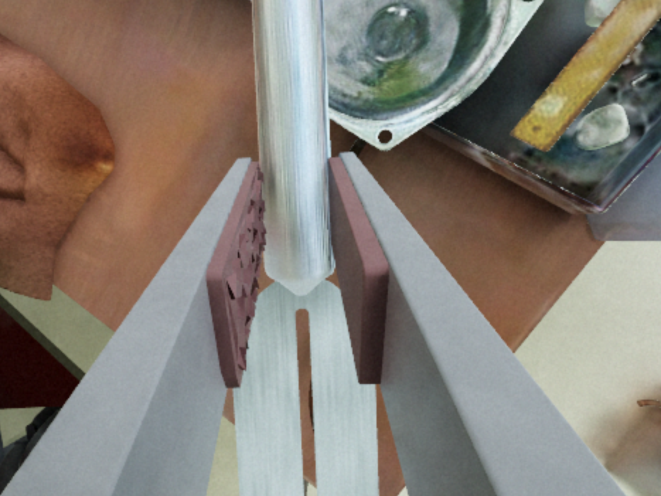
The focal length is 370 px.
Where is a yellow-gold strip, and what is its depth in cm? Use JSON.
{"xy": [592, 55], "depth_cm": 13.9}
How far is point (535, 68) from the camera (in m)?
0.15
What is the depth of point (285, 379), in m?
0.10
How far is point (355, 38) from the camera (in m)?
0.15
